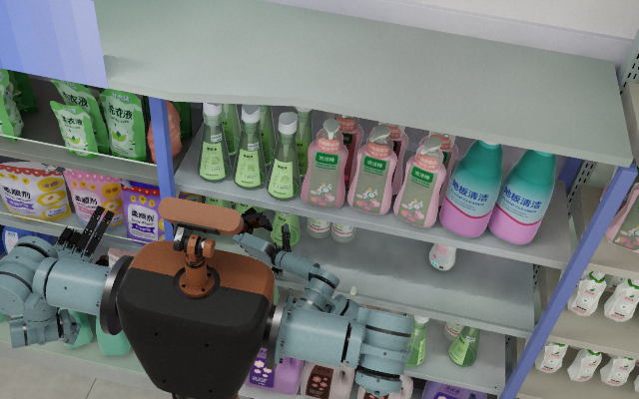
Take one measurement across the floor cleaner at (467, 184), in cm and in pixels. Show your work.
Real size ~ 11.3 cm
Endpoints: (450, 179), (498, 195)
Apparent size = sqrt((498 - 450)**2 + (195 - 179)**2) = 51 px
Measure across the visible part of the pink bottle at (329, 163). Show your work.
Real size ~ 8.6 cm
Endpoints: (308, 160), (345, 166)
Apparent size = sqrt((345 - 308)**2 + (166 - 160)**2) = 37 px
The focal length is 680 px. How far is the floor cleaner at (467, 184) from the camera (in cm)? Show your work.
Depth = focal length * real size / apparent size = 680 * 11.3 / 51 = 150.7 cm
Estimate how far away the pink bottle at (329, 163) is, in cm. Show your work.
Depth = focal length * real size / apparent size = 680 * 8.6 / 37 = 158.1 cm
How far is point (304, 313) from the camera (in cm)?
137.2
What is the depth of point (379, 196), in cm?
163.3
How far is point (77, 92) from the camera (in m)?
1.623
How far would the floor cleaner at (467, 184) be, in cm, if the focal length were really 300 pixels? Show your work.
Depth = focal length * real size / apparent size = 300 * 11.3 / 51 = 66.5 cm
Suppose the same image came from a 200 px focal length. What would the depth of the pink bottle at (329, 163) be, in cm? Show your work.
Depth = focal length * real size / apparent size = 200 * 8.6 / 37 = 46.5 cm
